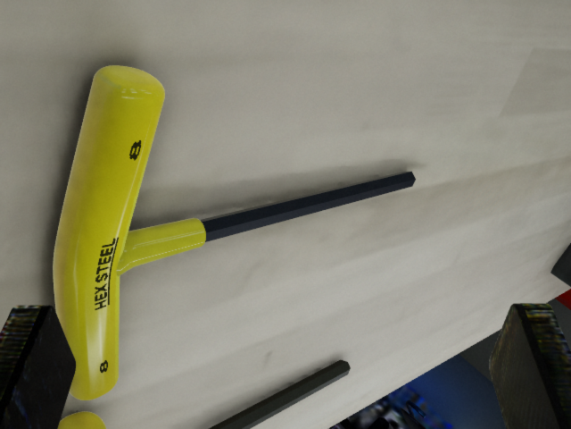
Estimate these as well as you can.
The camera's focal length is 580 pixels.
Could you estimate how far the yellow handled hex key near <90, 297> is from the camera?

0.188 metres.

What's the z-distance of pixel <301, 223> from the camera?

0.274 metres.

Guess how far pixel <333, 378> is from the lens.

0.382 metres.

